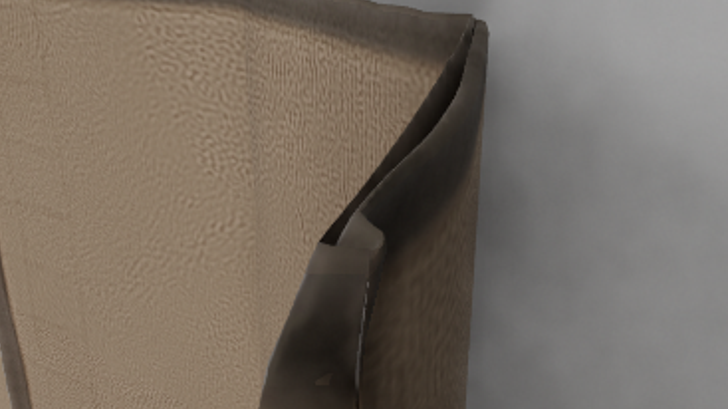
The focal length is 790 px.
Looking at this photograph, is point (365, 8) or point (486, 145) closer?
point (365, 8)

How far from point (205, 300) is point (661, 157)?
6.71 inches

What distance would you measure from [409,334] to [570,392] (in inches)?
6.20

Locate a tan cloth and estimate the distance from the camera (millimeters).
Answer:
(242, 243), 277 millimeters

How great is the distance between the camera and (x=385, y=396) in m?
0.094

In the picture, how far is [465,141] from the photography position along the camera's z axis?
10.7cm

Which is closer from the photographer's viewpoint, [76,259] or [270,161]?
[270,161]

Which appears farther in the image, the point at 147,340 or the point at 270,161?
the point at 147,340

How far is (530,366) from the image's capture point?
9.54 inches

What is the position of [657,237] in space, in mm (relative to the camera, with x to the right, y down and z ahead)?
(76, 9, 210)

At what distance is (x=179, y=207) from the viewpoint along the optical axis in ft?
0.944

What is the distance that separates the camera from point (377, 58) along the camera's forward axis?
190mm

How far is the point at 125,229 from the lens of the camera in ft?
1.006

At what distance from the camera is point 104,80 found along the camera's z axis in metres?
0.285

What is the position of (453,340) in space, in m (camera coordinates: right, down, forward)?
(0.013, 0.020, 0.118)

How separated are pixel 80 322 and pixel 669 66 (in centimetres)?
26.2

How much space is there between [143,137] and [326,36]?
0.350ft

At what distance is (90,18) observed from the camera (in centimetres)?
27.8
